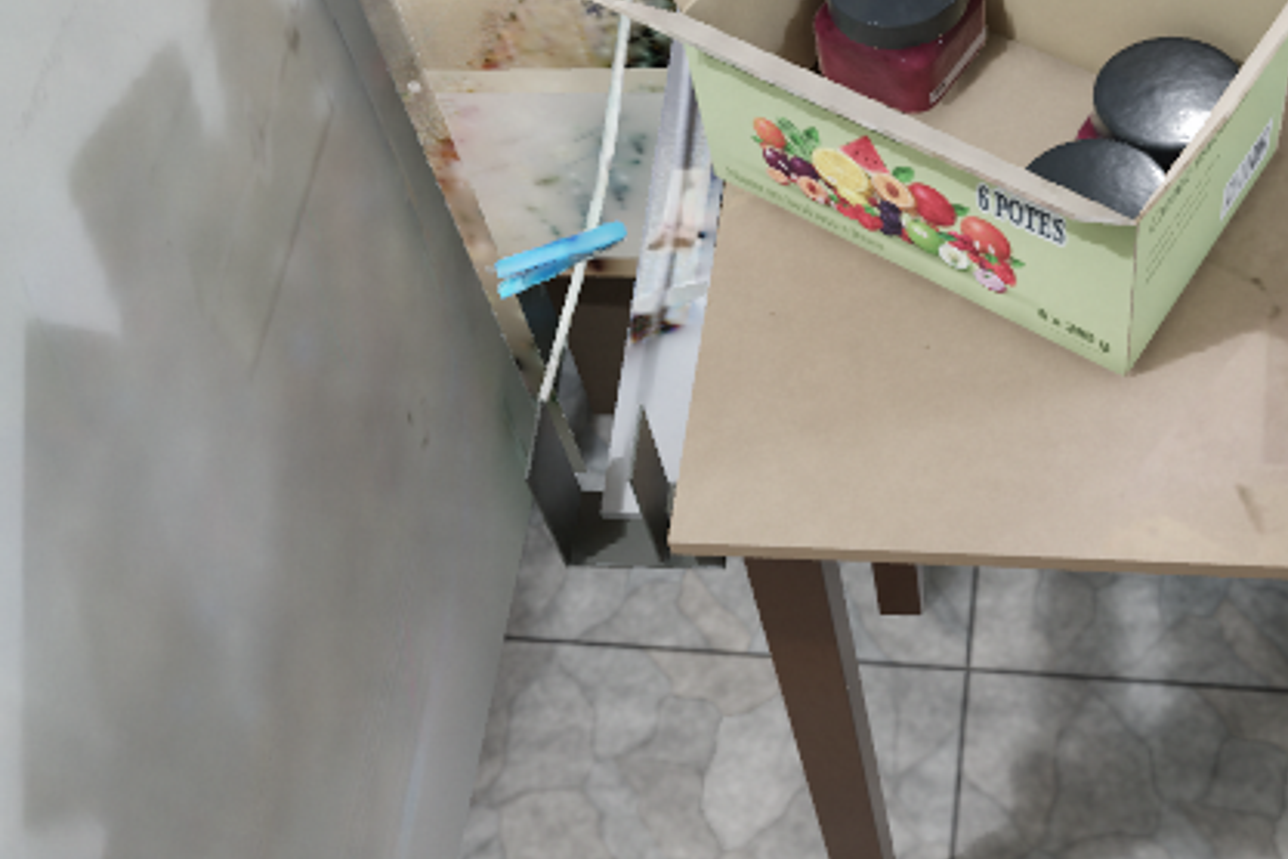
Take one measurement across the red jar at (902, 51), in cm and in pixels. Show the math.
Actual span ≈ 10.4 cm
Edge pixels: (818, 66), (985, 37)
Span in pixels = √((985 - 818)² + (66 - 37)²) = 169 px
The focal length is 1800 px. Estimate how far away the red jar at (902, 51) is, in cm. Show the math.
Distance = focal length × actual span / span in pixels = 1800 × 10.4 / 169 = 110.8 cm
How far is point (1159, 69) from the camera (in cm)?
101.2
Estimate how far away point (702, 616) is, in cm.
202.5
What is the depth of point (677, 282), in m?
1.14
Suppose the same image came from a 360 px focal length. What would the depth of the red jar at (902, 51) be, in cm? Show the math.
Distance = focal length × actual span / span in pixels = 360 × 10.4 / 169 = 22.2 cm
